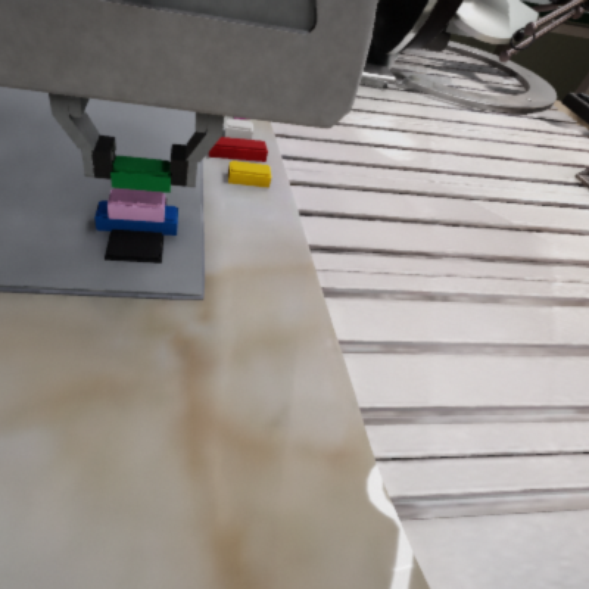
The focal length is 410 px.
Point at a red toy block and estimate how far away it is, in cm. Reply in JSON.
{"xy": [254, 147], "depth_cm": 33.2}
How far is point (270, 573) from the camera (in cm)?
13.9
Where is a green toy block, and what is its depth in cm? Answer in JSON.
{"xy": [152, 170], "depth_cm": 22.2}
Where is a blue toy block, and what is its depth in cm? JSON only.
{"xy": [105, 223], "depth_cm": 24.3}
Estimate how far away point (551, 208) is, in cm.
36.0
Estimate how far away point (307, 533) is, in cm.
15.0
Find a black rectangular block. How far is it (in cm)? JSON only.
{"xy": [146, 240], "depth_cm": 24.4}
